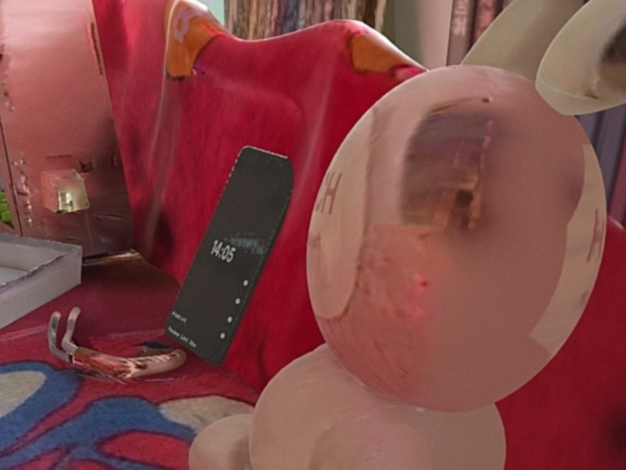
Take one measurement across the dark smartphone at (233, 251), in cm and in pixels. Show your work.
Physical size ~ 14.6 cm
Edges: (191, 351), (276, 154)
Size in the image = sqrt((276 - 191)**2 + (351 - 154)**2) = 215 px
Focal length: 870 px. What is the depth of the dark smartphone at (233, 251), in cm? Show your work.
Depth = focal length * physical size / size in the image = 870 * 14.6 / 215 = 59.1 cm
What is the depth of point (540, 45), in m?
0.422
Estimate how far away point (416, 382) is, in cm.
33.5
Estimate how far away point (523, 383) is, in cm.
35.0
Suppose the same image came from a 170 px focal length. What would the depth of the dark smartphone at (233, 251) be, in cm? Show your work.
Depth = focal length * physical size / size in the image = 170 * 14.6 / 215 = 11.5 cm
